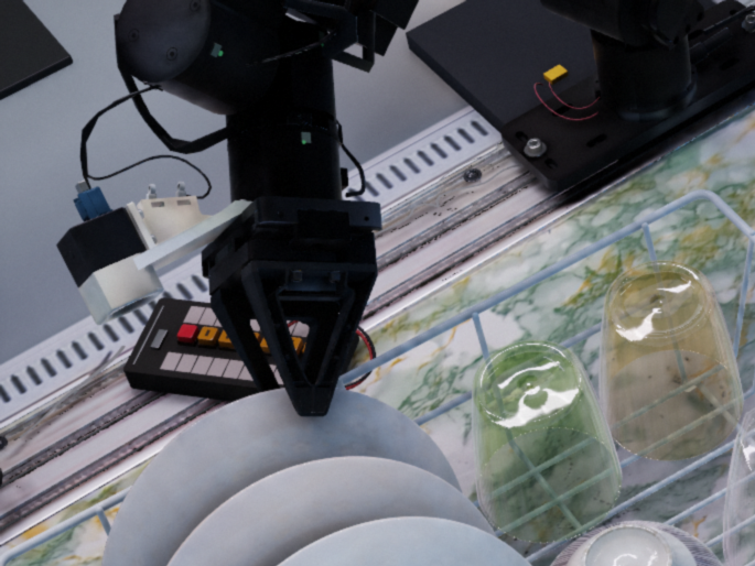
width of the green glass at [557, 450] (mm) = 76
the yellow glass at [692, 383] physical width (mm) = 76
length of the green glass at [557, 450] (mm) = 114
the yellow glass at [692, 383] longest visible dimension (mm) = 114
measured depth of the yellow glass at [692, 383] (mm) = 1119
